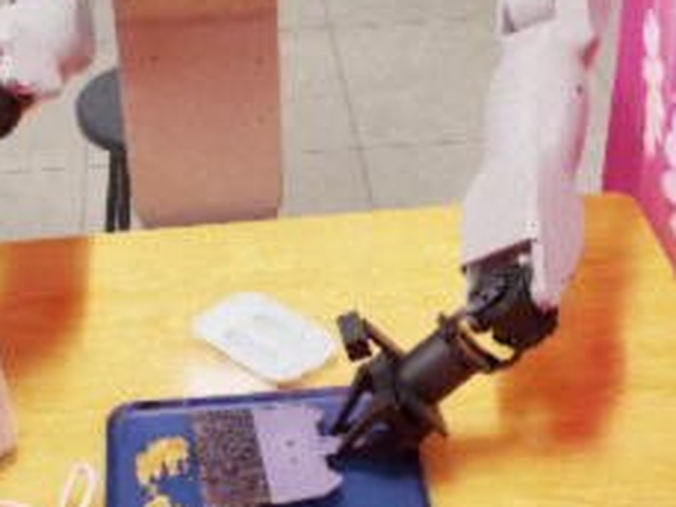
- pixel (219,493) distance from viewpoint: 1.51 m
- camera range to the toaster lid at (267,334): 1.73 m
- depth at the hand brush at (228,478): 1.52 m
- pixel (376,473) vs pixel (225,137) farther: pixel (225,137)
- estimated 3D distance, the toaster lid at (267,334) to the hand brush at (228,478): 0.24 m
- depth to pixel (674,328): 1.75 m
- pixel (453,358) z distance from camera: 1.50 m
